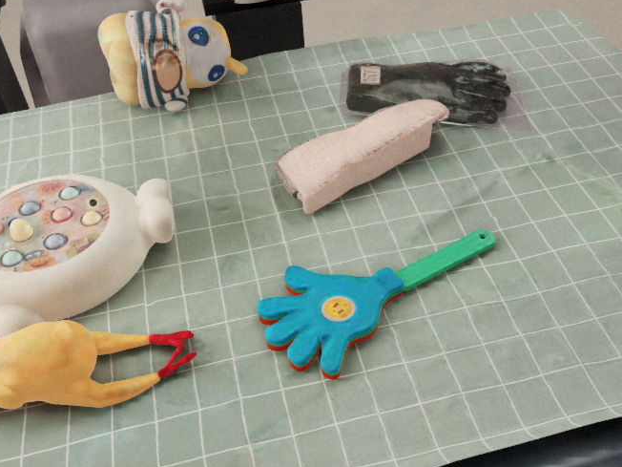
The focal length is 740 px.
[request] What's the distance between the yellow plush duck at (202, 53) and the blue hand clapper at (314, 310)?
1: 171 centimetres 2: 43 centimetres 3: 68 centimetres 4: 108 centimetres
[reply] 2
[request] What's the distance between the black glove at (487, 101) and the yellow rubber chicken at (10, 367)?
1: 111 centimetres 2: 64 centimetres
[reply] 2
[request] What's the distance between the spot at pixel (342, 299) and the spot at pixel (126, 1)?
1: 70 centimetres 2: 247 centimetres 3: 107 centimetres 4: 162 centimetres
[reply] 1
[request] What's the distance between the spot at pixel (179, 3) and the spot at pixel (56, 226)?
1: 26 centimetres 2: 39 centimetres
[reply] 2
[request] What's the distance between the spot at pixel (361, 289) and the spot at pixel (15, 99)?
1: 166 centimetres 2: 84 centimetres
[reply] 2
